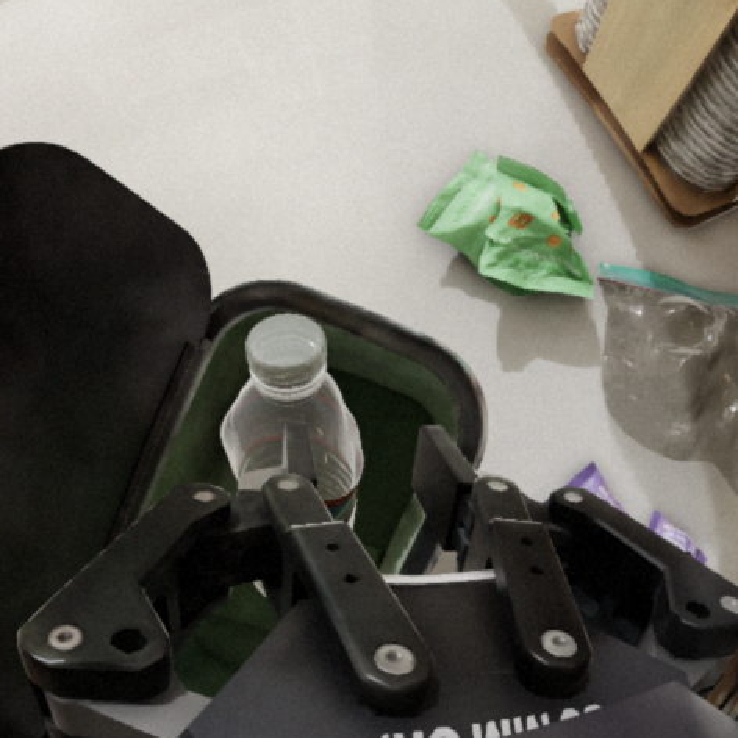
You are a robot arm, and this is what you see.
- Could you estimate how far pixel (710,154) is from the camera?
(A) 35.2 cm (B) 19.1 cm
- (A) 35.2 cm
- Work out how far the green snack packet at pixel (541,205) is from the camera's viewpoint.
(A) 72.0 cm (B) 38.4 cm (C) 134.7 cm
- (B) 38.4 cm
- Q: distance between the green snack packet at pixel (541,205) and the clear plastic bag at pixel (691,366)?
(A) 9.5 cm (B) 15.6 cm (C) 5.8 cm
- (B) 15.6 cm
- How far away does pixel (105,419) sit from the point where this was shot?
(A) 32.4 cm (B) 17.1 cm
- (B) 17.1 cm
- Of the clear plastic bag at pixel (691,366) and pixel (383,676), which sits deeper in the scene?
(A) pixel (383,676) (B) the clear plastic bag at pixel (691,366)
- (B) the clear plastic bag at pixel (691,366)
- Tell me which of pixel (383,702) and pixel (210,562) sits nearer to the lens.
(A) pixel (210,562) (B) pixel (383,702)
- (B) pixel (383,702)
